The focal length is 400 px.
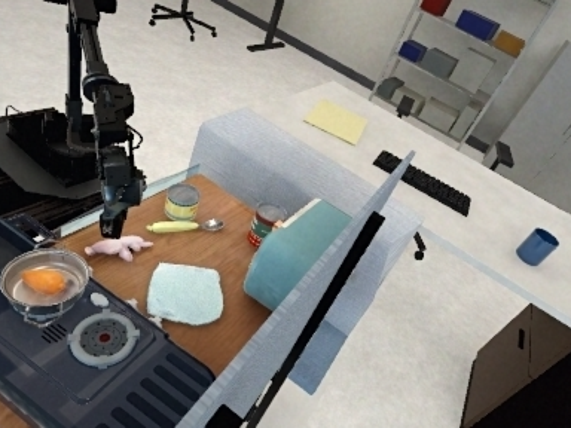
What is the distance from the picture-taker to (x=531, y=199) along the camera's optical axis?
1.592 m

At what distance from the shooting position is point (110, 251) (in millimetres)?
708

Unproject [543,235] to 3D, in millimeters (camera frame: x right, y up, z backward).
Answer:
(805, -67, -1196)

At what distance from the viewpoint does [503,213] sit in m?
1.408

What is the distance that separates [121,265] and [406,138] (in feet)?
4.240

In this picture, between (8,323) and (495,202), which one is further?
(495,202)

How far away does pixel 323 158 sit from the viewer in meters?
1.006

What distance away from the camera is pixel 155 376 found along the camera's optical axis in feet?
1.786

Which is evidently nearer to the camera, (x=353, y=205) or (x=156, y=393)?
(x=156, y=393)

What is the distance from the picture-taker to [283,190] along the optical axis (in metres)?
0.998

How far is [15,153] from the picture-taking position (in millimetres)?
866

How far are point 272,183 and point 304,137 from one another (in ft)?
1.322

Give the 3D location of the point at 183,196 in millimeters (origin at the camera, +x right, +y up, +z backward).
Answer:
(-206, 35, -830)

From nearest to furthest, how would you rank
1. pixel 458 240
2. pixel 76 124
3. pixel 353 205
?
1. pixel 76 124
2. pixel 353 205
3. pixel 458 240

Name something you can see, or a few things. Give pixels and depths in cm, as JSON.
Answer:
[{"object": "pink plush toy", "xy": [107, 247], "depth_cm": 70.8}, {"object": "spoon", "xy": [211, 223], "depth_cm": 86.1}, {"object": "black computer keyboard", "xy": [458, 204], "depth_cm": 130.2}, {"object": "light blue cloth", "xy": [204, 297], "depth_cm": 70.8}, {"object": "silver pot", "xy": [17, 296], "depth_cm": 55.6}]

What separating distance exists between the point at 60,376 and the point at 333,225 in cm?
47.0

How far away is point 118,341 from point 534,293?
1.066 meters

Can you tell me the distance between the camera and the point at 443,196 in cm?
130.7
